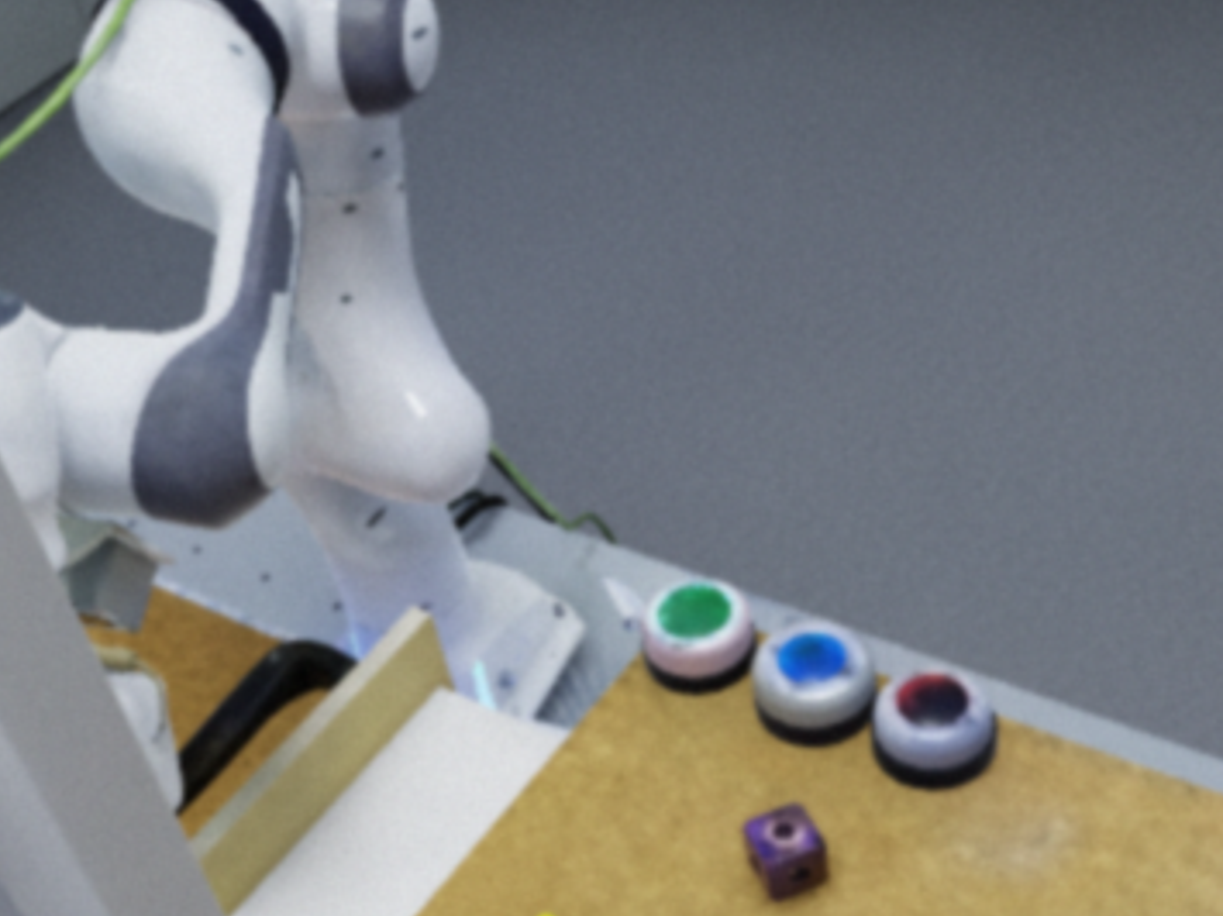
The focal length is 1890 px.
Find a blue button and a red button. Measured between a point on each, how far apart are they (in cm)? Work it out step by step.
Blue button: at (814, 714), depth: about 106.8 cm
Red button: at (900, 752), depth: about 104.3 cm
Offset in the image plane: about 4.9 cm
Depth offset = 106.8 - 104.3 = 2.5 cm
Total distance = sqrt(offset in the image plane^2 + depth offset^2) = sqrt(4.9^2 + 2.5^2) = 5.5 cm
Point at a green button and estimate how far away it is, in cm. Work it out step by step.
Position in the image: (683, 659)
Edge pixels: (640, 637), (757, 637)
Size in the image = 757 - 640 = 117 px
True size: about 7.0 cm
Depth = focal length * true size / size in the image = 1890 * 7.0 / 117 = 113.1 cm
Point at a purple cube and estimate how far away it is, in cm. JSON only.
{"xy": [787, 838], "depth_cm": 101.2}
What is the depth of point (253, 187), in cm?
102.4
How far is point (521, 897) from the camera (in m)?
1.048
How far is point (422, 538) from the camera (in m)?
1.544
